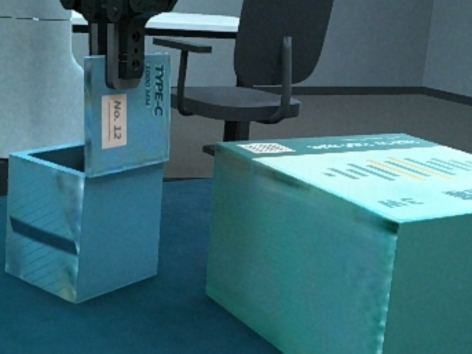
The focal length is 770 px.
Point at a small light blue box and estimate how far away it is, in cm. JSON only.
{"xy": [114, 181], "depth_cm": 47.1}
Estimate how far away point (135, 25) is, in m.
0.44
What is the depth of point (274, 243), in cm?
42.9
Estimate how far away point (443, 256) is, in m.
0.37
